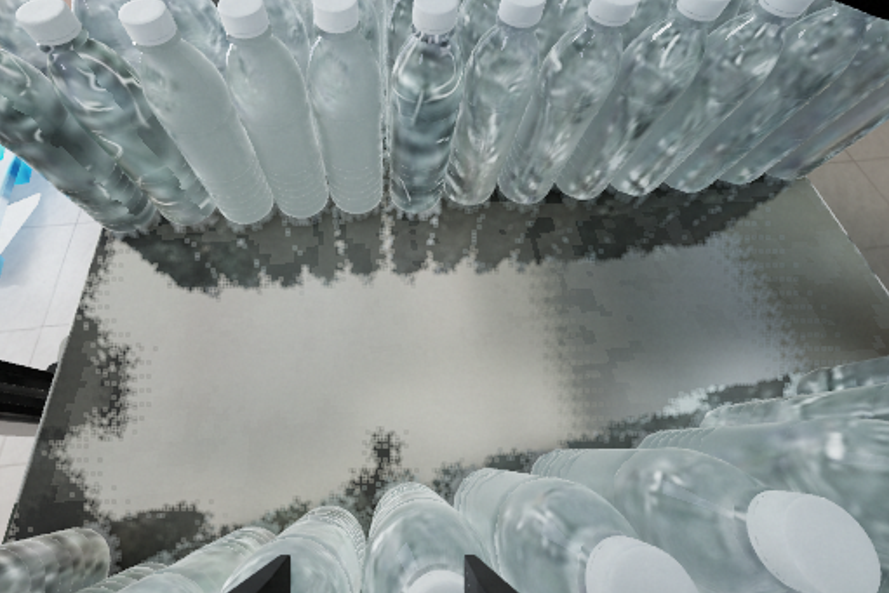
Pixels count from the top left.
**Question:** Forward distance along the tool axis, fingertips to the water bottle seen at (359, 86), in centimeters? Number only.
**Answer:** 17.2

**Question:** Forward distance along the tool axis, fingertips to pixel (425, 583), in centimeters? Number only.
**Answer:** 2.2

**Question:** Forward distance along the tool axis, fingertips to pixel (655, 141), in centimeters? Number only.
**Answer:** 26.6

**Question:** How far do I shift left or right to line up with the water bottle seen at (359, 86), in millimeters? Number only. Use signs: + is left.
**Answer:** +20

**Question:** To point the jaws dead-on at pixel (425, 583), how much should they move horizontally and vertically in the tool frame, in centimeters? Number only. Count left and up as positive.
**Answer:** (-1.4, -1.8)

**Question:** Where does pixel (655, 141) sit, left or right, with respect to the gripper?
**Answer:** right

